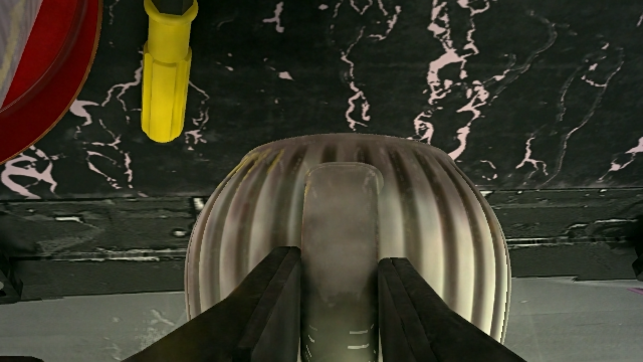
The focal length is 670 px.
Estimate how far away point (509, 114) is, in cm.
34.5
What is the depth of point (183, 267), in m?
0.458
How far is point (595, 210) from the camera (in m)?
0.443
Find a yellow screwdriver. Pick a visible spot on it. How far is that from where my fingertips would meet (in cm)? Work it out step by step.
Where the fingertips would meet: pixel (339, 246), depth ≈ 14.5 cm
Yellow screwdriver: pixel (175, 69), depth ≈ 27.4 cm
Forward = object depth − fingertip depth = 27.4 − 14.5 = 12.9 cm
Right of the fingertips ≈ -6.4 cm
Down from the fingertips ≈ -6.0 cm
Total distance = √(forward² + right² + down²) = √(12.9² + (-6.4)² + (-6.0)²) = 15.6 cm
